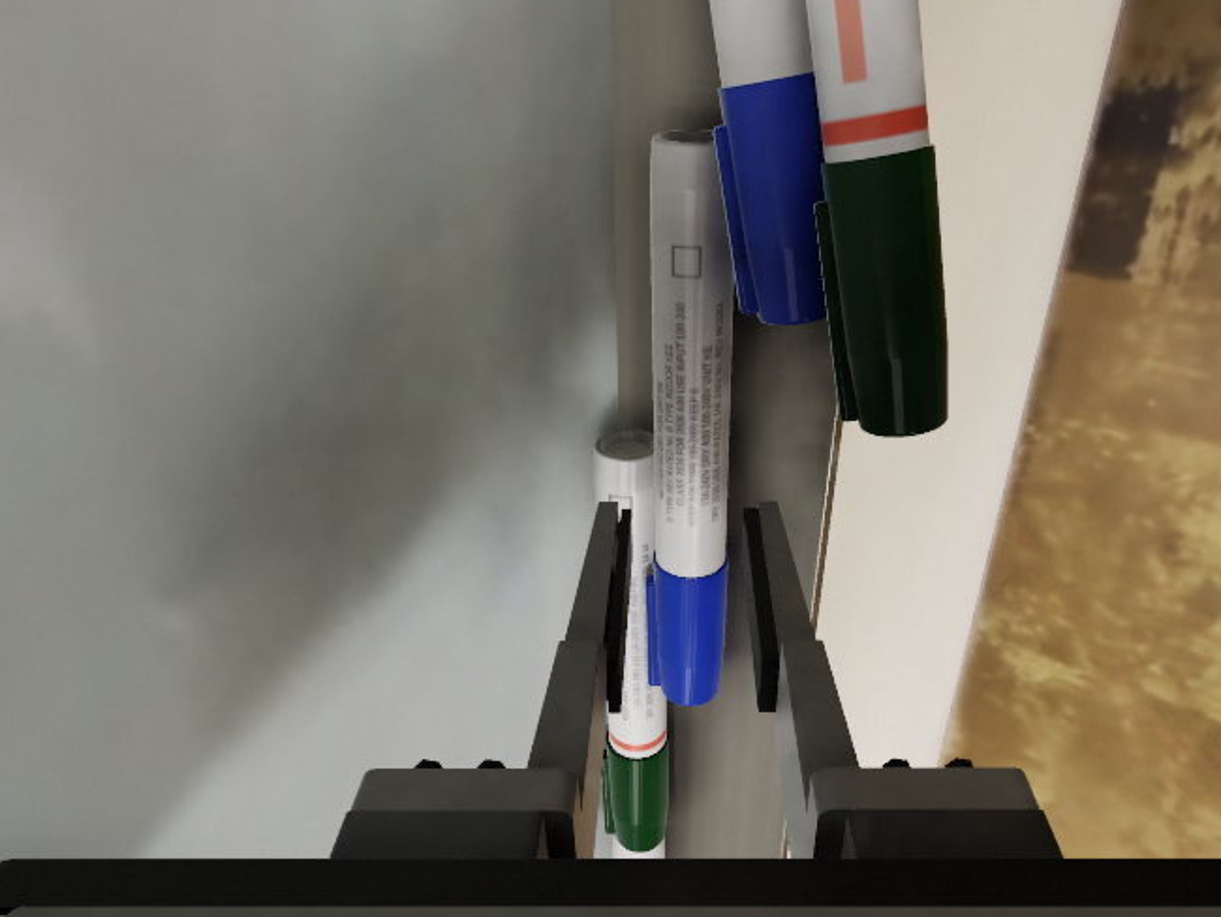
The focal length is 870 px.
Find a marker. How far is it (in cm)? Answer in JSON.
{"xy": [692, 171], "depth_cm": 15.6}
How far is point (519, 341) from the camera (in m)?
0.17
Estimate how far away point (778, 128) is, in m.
0.14
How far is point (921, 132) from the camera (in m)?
0.13
